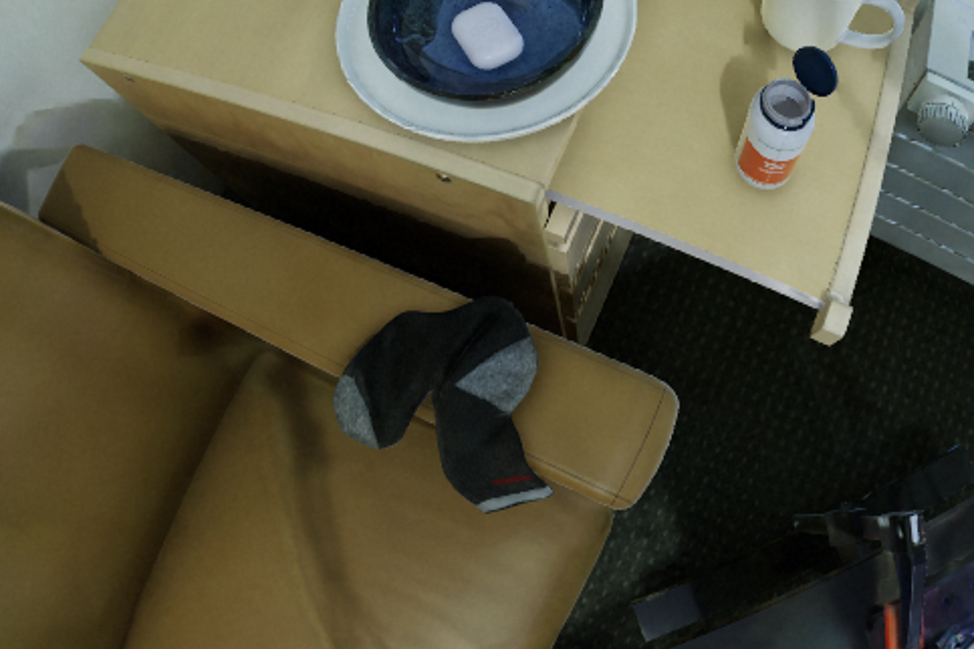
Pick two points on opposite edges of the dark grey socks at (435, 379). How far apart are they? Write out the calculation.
Actual size ≈ 14.5 cm
Endpoints: (423, 312), (456, 491)
Apparent size = √((456 - 423)² + (491 - 312)²) = 182 px
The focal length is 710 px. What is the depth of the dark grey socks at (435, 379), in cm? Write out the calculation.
Distance = focal length · actual size / apparent size = 710 · 14.5 / 182 = 56.6 cm
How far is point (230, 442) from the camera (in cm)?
85.4
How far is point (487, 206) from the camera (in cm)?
59.8
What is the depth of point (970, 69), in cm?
58.4
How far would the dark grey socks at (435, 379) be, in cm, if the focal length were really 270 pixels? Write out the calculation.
Distance = focal length · actual size / apparent size = 270 · 14.5 / 182 = 21.5 cm
